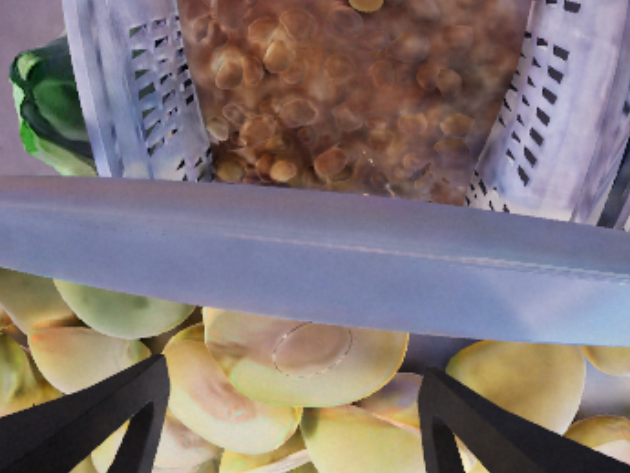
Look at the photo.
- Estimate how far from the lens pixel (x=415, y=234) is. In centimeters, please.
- Roughly 6.9 cm.
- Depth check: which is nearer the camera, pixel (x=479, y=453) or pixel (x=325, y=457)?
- Pixel (x=479, y=453).
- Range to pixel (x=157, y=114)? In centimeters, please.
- Roughly 31.2 cm.
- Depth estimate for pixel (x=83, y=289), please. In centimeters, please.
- Roughly 11.6 cm.
